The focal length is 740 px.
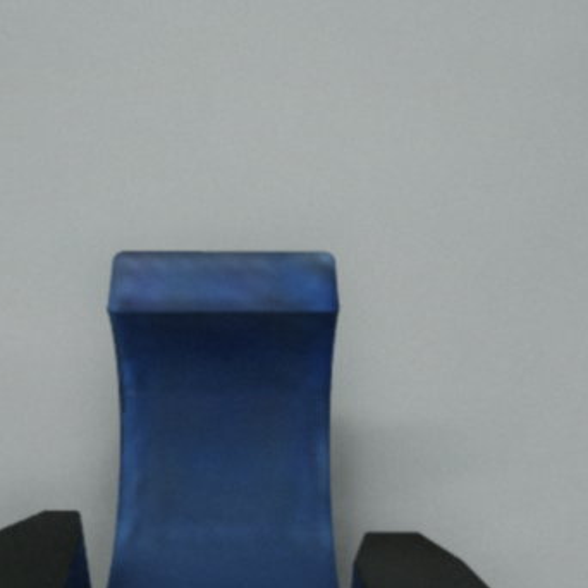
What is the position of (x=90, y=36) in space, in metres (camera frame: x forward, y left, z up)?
(0.201, 0.055, 0.068)

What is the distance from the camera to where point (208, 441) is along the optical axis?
101mm

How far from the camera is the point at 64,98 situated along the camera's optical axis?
0.609 ft

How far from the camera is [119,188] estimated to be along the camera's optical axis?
0.168 meters

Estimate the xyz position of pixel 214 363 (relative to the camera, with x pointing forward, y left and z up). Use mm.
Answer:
(99, 11, -9)

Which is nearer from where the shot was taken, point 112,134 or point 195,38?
point 112,134

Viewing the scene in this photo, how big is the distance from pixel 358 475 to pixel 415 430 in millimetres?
14

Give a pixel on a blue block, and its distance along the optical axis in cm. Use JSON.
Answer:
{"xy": [226, 349], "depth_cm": 9.8}

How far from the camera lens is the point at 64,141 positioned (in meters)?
0.176

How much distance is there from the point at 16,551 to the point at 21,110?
136 millimetres

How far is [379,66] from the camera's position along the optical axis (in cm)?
19.8

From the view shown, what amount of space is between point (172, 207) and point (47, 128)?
4.1 cm

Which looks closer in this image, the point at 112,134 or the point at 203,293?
the point at 203,293

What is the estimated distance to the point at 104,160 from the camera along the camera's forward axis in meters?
0.173

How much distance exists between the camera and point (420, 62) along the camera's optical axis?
20.0 centimetres

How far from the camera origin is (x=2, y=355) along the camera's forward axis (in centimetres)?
13.9

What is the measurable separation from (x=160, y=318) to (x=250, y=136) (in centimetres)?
9.6

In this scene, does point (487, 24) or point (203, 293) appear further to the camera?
point (487, 24)
